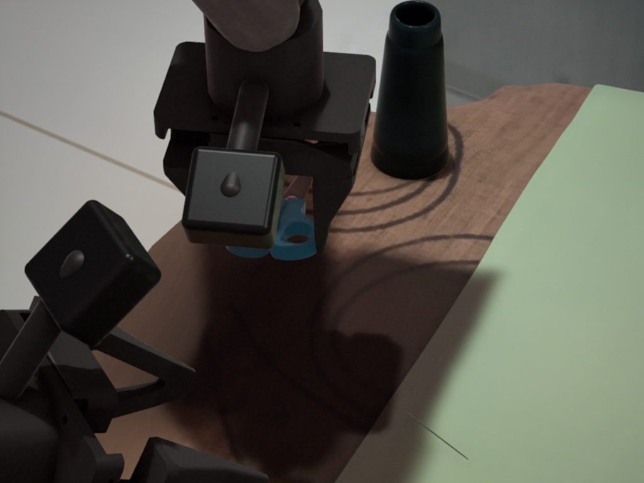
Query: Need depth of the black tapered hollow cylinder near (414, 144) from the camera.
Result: Somewhere near 4.1 feet.
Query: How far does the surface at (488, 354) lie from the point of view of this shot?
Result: 3.8 feet from the camera.
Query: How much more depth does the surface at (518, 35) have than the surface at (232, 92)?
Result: Around 3.8 feet deeper.
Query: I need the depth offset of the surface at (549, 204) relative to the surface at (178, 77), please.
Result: It's 0.6 feet deeper.
